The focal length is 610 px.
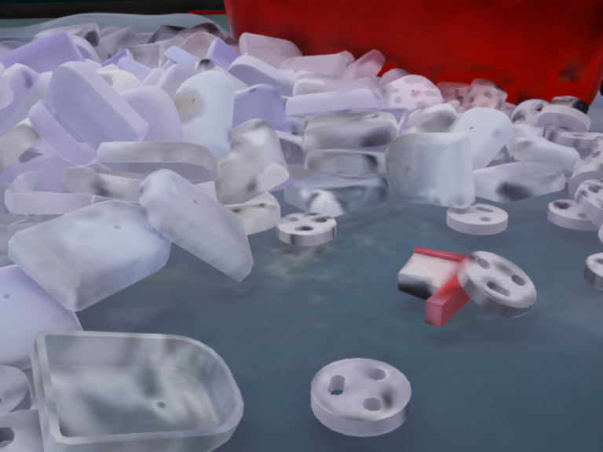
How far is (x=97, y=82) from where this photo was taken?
173 mm

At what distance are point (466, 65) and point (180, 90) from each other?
161 millimetres

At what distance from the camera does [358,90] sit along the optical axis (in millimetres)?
204

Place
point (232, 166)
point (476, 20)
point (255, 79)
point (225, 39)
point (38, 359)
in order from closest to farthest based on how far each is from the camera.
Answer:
1. point (38, 359)
2. point (232, 166)
3. point (255, 79)
4. point (476, 20)
5. point (225, 39)

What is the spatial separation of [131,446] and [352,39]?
249mm

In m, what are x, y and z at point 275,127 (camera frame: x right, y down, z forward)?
(-0.010, -0.037, 0.230)

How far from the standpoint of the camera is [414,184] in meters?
0.19

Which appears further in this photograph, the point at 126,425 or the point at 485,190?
the point at 485,190

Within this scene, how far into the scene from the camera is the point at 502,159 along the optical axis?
0.23m

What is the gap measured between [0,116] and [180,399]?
0.448 ft

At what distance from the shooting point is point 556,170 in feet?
0.65

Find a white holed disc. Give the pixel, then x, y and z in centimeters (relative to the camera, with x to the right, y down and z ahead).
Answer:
(378, 387), at (1.4, 2.8, 10.7)

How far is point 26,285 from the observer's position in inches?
4.99

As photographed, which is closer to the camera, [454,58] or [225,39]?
[454,58]

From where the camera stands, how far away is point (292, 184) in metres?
0.20

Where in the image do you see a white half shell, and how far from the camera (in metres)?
[447,176], 0.181 metres

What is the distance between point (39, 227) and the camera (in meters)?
0.13

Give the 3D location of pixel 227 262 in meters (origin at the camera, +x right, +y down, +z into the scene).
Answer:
(-0.018, 0.009, 0.148)

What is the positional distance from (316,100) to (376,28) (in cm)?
10.5
